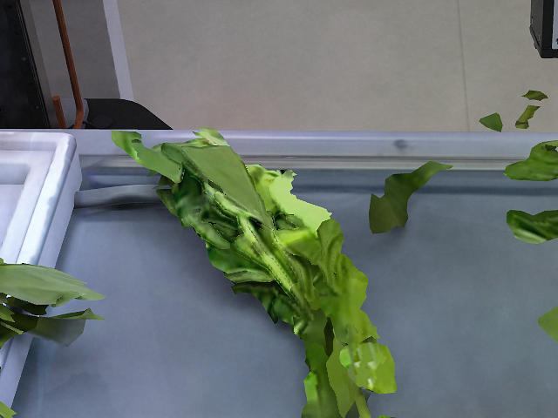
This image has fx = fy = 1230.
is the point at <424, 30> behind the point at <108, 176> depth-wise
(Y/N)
Y.

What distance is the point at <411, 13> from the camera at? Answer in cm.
240 cm.

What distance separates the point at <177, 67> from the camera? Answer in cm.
231 cm.

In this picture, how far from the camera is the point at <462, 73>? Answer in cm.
226 cm.

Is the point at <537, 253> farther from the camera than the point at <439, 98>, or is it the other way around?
The point at <439, 98>.

